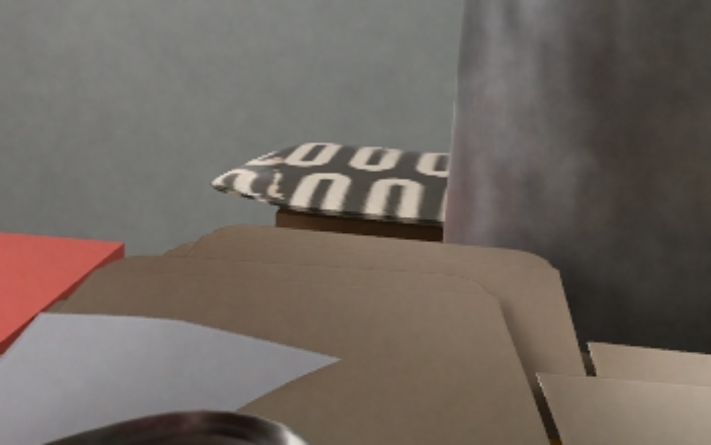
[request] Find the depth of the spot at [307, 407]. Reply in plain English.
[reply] Close to 15.4 cm.
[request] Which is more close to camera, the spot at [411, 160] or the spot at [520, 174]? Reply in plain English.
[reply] The nearer one is the spot at [520, 174].
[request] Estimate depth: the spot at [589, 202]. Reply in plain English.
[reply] Looks like 24.1 cm.
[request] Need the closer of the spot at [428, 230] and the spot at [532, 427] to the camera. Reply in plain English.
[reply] The spot at [532, 427], it seems.
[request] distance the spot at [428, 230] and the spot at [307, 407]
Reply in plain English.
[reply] Best guess: 95.0 cm.
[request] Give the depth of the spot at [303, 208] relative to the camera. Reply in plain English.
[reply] Roughly 107.9 cm.
